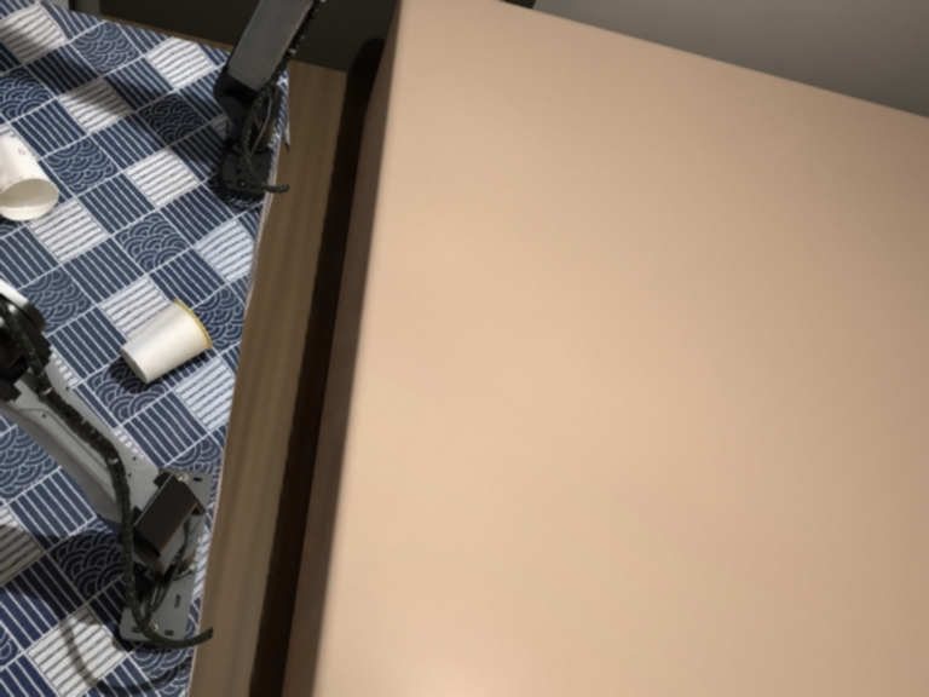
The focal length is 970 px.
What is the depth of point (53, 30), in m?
1.426
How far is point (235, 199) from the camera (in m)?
1.385
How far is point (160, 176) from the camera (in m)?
1.373
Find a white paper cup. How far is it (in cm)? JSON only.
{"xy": [161, 353], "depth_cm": 119.2}
